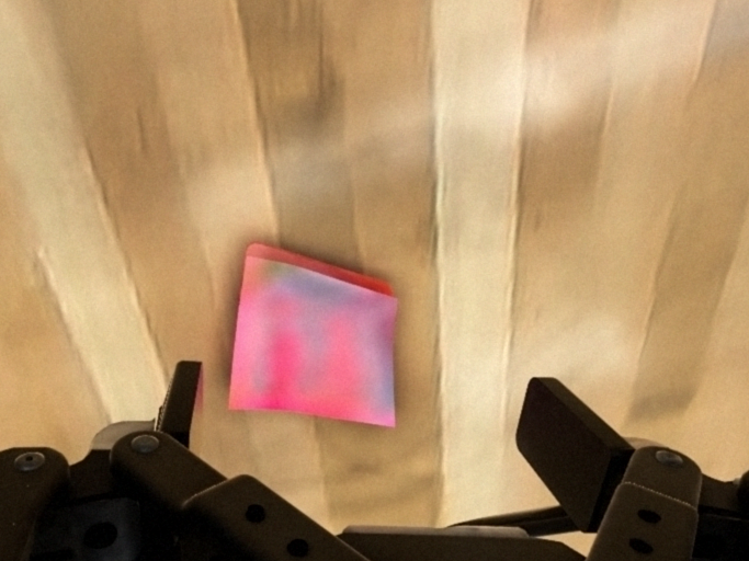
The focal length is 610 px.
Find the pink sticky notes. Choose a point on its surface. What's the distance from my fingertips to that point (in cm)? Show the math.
Where the fingertips would meet: pixel (359, 379), depth ≈ 17.0 cm
Pink sticky notes: pixel (287, 362), depth ≈ 22.2 cm
Ahead = object depth - fingertip depth = 22.2 - 17.0 = 5.2 cm
Right of the fingertips ≈ -2.1 cm
Down from the fingertips ≈ -0.3 cm
Distance = √(ahead² + right² + down²) = √(5.2² + (-2.1)² + (-0.3)²) = 5.6 cm
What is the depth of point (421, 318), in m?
0.223
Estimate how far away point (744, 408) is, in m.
0.258
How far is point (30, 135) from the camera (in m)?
0.179
